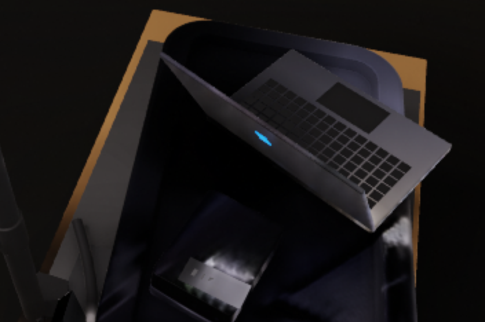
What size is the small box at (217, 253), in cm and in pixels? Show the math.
Real span ≈ 16.2 cm
Edge pixels: (183, 312), (246, 206)
Span in the image = √((246 - 183)² + (312 - 206)²) = 123 px
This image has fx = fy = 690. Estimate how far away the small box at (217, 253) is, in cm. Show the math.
Distance = focal length · real span / span in the image = 690 · 16.2 / 123 = 90.9 cm
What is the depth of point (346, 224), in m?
0.976
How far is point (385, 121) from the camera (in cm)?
105.4
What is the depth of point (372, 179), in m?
0.984
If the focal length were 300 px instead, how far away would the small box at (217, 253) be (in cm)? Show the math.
Distance = focal length · real span / span in the image = 300 · 16.2 / 123 = 39.5 cm
